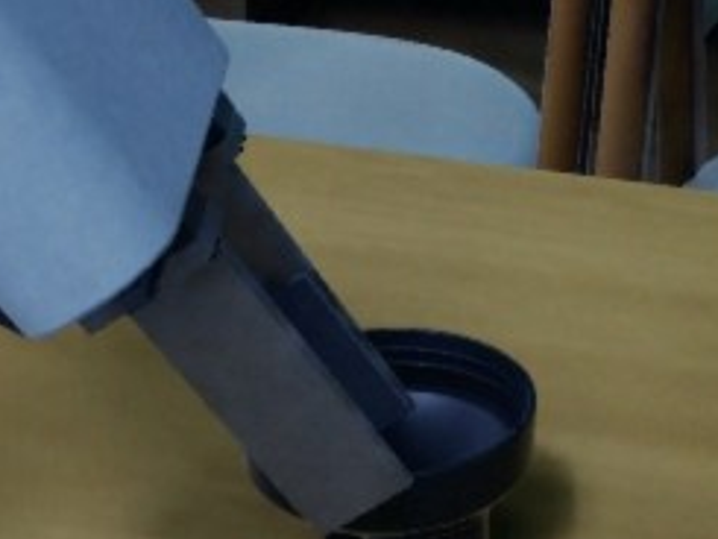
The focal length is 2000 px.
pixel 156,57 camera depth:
0.508m
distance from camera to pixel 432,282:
0.744m
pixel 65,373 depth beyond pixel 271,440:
0.173m
